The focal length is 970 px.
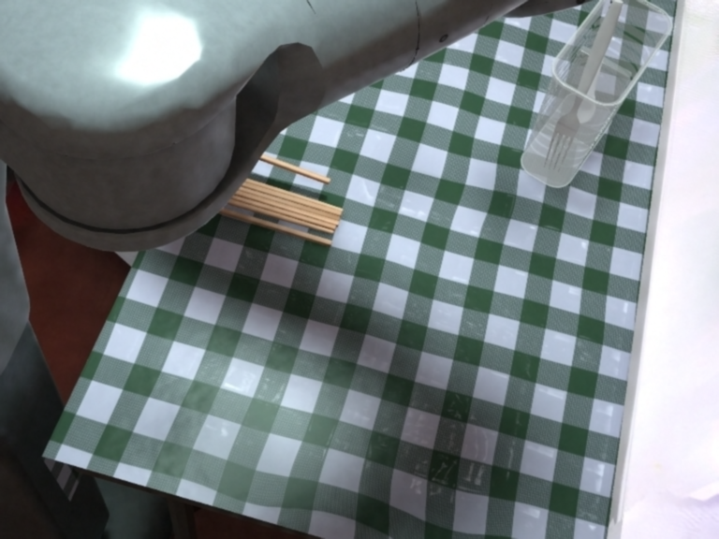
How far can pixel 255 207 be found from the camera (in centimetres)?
101.6

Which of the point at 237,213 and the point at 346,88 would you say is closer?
the point at 346,88

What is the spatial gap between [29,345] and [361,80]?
1.582ft

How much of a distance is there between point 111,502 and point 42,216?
1.05m

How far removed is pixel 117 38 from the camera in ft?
1.33

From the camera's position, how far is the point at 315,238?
1006 millimetres

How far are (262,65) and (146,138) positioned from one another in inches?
4.11

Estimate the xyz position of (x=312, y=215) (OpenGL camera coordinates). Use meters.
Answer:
(-0.050, 0.056, -1.019)

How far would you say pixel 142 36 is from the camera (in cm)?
40.9

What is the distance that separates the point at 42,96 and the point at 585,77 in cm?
72.2

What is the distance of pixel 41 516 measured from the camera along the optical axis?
105.1cm

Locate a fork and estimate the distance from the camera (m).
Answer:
[596, 48], 0.983 m

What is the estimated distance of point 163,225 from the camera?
0.47 metres

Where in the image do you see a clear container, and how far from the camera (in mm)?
[597,120], 968 mm

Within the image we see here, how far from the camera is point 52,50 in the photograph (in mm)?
401

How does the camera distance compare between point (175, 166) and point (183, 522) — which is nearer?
point (175, 166)

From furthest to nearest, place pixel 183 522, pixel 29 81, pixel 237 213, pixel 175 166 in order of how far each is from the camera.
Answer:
pixel 183 522 → pixel 237 213 → pixel 175 166 → pixel 29 81

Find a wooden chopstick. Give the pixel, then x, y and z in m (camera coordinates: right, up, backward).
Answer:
(274, 163), at (-0.088, 0.111, -1.015)

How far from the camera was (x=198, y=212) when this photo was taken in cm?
48.2

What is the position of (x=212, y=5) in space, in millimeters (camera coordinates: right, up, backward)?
(-64, 116, -426)
